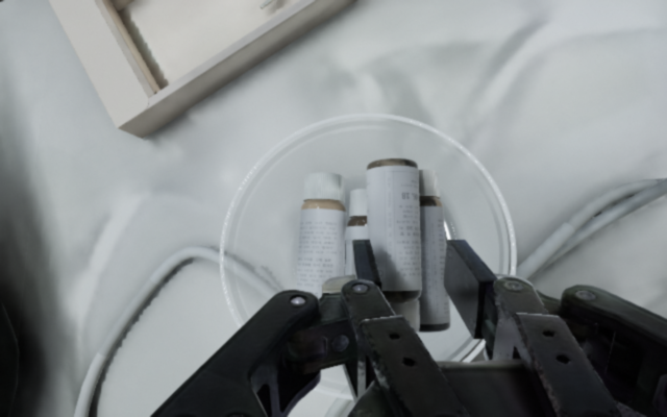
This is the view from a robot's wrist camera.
Question: Work out how far pixel (90, 31) is from the camera's viewpoint.
Answer: 25.4 centimetres

Question: 8 centimetres: is pixel (371, 301) farther than that from the camera?
Answer: yes

Question: What's the as-the-crow-flies distance from pixel (183, 412) to pixel (90, 31)?
Answer: 25.8 centimetres

Question: Pixel (390, 76) closer than 13 centimetres to the lens?
Answer: no

Question: Judging from the image, how far is pixel (91, 367) from pixel (319, 103)?
Answer: 21.2 centimetres

